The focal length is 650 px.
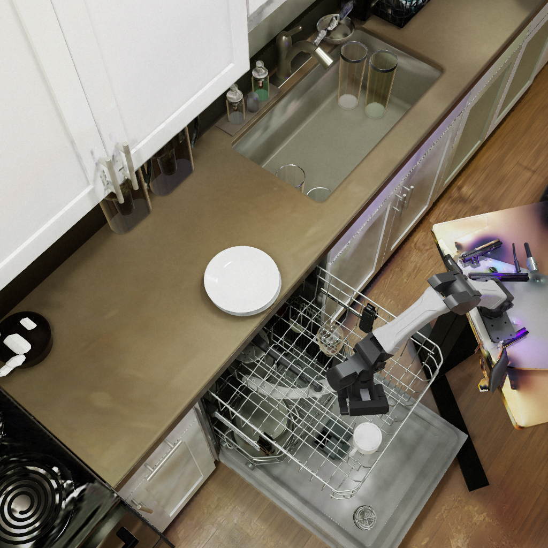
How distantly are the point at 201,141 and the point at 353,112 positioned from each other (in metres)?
0.668

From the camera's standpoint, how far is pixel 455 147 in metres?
2.641

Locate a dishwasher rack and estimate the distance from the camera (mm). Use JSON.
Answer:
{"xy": [365, 318], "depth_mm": 1997}

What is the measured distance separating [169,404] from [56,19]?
0.952 metres

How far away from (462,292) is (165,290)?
31.15 inches

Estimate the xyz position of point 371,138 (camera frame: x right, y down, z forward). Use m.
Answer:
(0.352, -0.492, 2.371)

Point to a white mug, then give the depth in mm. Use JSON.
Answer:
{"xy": [363, 436], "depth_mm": 1812}

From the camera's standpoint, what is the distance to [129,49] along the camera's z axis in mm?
1230

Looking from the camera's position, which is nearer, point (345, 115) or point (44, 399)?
point (44, 399)

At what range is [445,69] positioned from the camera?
7.224ft

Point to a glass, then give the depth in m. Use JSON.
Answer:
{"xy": [350, 81], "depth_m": 2.307}

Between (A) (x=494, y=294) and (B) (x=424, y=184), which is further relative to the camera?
(B) (x=424, y=184)

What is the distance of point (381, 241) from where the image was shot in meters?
2.498

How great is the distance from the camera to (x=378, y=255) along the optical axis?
8.475 ft

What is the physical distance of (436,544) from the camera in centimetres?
232.5

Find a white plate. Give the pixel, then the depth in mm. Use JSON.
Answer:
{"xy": [233, 268], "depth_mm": 1801}

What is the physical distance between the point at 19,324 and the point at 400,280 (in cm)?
165.2

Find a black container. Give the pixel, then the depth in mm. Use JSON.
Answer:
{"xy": [28, 350], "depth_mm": 1667}

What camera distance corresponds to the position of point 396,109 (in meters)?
2.437

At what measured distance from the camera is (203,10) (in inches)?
52.80

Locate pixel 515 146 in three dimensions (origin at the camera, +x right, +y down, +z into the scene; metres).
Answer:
(1.185, -0.626, 3.206)

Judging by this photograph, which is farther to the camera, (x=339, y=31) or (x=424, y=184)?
(x=424, y=184)
